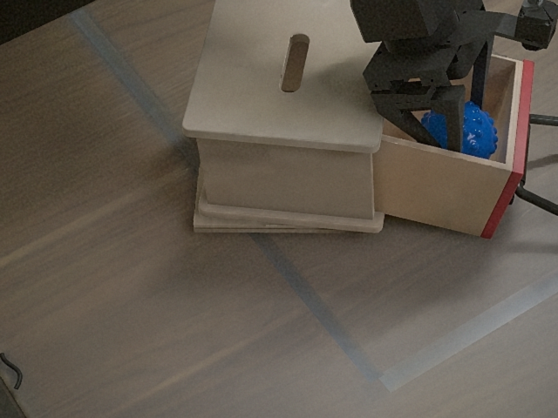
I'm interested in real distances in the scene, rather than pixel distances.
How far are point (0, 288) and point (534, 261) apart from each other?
423 millimetres

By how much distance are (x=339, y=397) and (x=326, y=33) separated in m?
0.284

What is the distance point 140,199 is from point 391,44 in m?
0.269

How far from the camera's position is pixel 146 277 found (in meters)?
1.290

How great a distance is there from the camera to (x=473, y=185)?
124.0 cm

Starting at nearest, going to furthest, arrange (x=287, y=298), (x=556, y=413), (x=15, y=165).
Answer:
(x=556, y=413) → (x=287, y=298) → (x=15, y=165)

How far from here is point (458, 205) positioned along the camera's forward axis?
1264mm

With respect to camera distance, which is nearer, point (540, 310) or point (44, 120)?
point (540, 310)

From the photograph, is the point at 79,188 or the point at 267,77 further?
the point at 79,188

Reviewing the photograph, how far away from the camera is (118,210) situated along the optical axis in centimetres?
133.2

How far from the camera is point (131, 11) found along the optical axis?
1.468 meters

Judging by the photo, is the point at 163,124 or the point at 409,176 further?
the point at 163,124

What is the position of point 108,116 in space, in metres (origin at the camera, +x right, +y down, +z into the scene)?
(-0.146, -0.080, 1.394)

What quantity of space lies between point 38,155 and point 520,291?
0.420 meters

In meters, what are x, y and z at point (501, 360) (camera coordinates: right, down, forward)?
(0.168, 0.114, 1.223)

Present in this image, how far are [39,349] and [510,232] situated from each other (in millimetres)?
382

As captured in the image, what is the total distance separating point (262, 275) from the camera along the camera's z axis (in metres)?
1.284

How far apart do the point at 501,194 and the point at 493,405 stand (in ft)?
0.533

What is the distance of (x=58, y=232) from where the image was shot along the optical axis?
1.322m

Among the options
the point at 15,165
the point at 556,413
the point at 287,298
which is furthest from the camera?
the point at 15,165

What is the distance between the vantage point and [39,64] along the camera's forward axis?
4.712 feet

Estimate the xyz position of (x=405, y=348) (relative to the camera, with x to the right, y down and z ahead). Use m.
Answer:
(0.096, 0.106, 1.234)

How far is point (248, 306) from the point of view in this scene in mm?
1267
